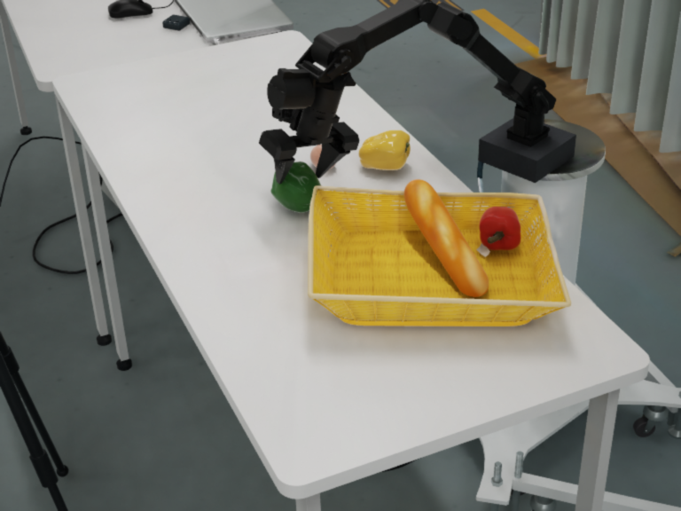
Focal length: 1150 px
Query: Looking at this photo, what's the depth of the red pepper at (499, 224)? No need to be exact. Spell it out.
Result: one hundred ninety centimetres
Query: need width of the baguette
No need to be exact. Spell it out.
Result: five centimetres
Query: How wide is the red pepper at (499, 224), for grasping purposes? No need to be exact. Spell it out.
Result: seven centimetres
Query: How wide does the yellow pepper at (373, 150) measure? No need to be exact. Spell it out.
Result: ten centimetres
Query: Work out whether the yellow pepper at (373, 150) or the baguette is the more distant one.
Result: the yellow pepper
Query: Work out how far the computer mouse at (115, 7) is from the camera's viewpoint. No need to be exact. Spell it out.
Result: two hundred eighty-eight centimetres
